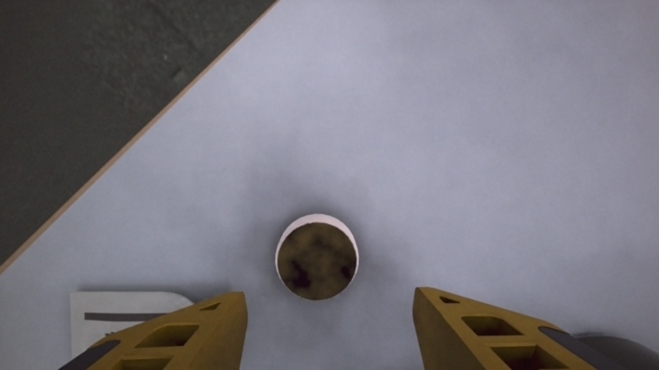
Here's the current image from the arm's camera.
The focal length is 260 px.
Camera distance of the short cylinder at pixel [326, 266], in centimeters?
Depth: 10.9 cm.
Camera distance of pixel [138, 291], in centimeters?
Depth: 12.1 cm.
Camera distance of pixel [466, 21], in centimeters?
Depth: 11.9 cm.
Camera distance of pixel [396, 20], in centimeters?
Depth: 11.8 cm.
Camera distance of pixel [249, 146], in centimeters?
Depth: 11.9 cm.
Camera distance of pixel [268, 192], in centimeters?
Depth: 12.0 cm.
